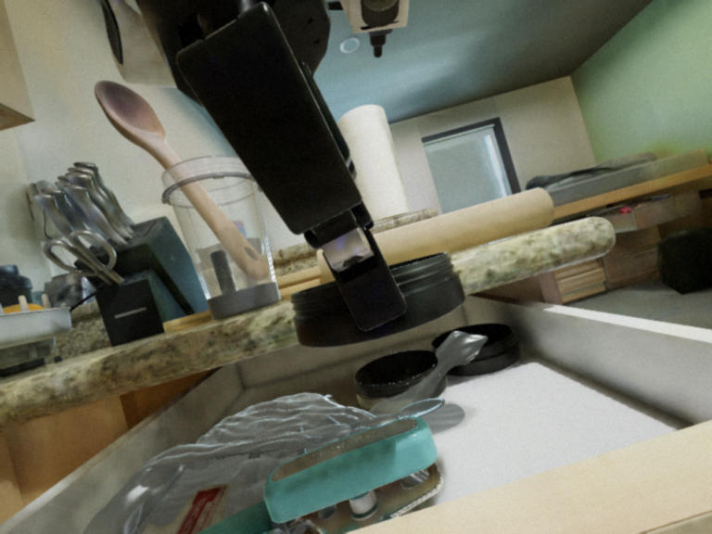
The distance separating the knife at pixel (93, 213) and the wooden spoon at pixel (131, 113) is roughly 7.9 inches.
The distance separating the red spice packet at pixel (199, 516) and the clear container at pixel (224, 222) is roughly 9.3 inches.
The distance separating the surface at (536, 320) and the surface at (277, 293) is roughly 10.6 inches.
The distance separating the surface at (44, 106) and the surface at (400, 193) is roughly 57.1 inches.
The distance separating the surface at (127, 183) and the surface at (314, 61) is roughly 72.9 inches.
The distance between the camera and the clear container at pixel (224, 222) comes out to 12.2 inches.
